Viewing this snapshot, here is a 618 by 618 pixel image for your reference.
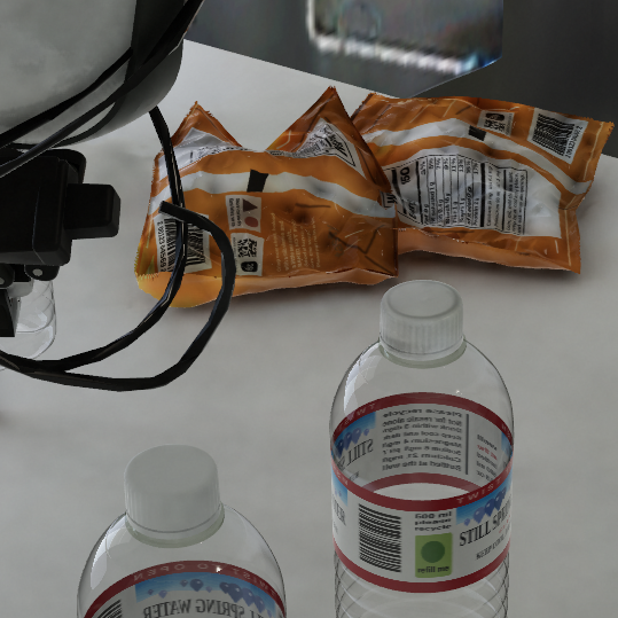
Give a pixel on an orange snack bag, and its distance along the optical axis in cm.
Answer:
(284, 231), 106.7 cm

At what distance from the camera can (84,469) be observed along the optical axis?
0.939 meters

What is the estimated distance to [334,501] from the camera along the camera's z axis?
0.716m

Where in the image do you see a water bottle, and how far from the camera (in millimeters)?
(409, 588), 705 millimeters

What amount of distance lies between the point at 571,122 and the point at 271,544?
0.375 meters

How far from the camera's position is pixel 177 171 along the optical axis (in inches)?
31.89

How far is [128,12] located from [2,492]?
35.8cm

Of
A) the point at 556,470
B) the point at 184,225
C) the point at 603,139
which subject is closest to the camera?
the point at 184,225

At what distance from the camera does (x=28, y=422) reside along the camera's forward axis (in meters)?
0.973

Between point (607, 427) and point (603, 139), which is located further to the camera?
point (603, 139)

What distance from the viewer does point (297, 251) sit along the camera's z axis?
1.064m

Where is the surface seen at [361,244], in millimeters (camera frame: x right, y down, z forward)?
(27, -33, 1059)

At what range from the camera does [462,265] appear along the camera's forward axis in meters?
1.086

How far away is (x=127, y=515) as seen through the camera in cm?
60.6

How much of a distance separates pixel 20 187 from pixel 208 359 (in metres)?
0.285

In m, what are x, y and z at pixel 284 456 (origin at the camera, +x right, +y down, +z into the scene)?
(-0.011, 0.068, 0.944)

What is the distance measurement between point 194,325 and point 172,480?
1.464 ft

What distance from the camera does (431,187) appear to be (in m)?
1.109

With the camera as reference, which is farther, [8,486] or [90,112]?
[8,486]
